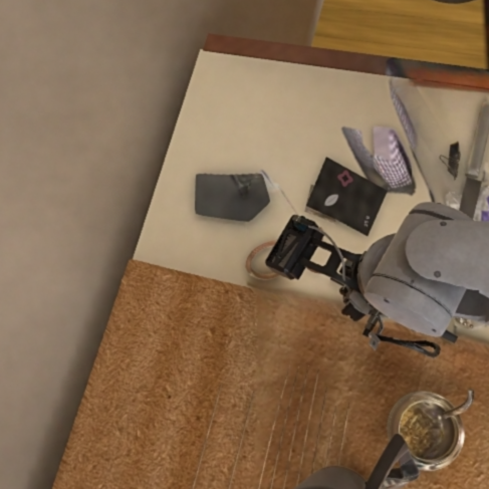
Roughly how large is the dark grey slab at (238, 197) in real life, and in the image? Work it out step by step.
Actual size ~ 10.8 cm
Opposite edges: (194, 197), (268, 197)
Apparent size = 268 - 194 = 74 px
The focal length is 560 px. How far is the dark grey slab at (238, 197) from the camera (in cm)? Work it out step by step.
Depth = focal length * actual size / apparent size = 560 * 10.8 / 74 = 81.7 cm
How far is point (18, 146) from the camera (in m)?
0.596
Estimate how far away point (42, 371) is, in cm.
71.4
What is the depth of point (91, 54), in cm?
68.8
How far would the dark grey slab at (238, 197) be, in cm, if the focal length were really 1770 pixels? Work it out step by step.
Depth = focal length * actual size / apparent size = 1770 * 10.8 / 74 = 258.3 cm
